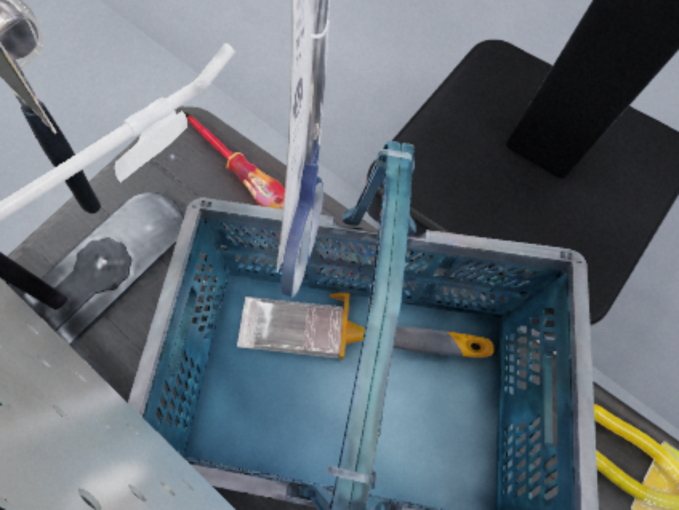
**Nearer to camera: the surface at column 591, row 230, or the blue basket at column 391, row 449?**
The blue basket at column 391, row 449.

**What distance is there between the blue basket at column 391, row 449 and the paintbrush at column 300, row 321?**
Roughly 14.2 centimeters in a straight line.

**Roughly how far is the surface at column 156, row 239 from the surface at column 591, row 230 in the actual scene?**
About 94.7 centimeters, straight-line.

